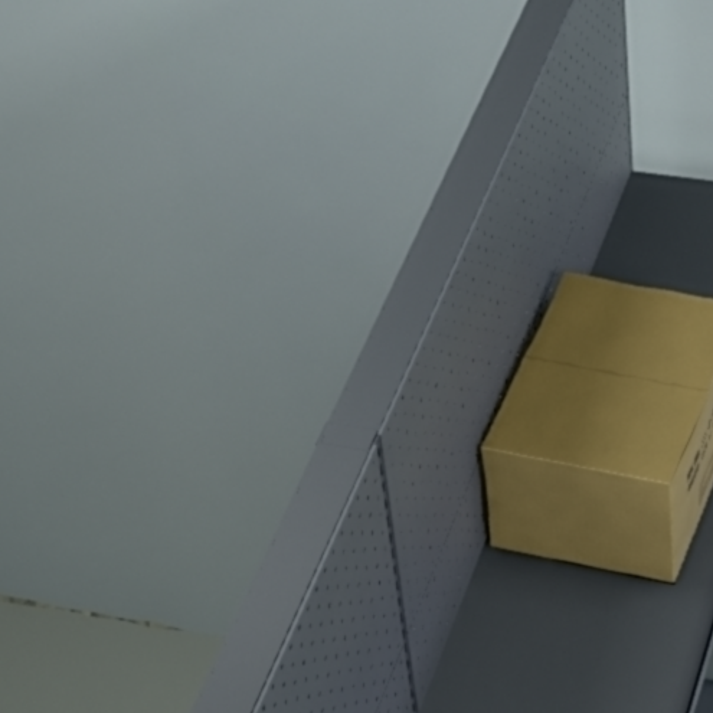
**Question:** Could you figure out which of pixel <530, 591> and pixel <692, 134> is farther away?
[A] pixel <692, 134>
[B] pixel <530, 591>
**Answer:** [A]

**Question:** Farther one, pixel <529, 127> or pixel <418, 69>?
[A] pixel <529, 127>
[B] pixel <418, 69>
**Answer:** [B]

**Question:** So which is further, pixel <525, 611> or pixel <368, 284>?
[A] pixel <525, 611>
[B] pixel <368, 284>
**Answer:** [B]

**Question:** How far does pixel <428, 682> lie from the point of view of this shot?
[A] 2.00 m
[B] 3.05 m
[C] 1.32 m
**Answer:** [B]

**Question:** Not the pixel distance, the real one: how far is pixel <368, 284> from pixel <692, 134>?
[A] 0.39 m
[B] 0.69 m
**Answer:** [B]

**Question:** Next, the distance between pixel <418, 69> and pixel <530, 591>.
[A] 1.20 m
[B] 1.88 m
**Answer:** [A]

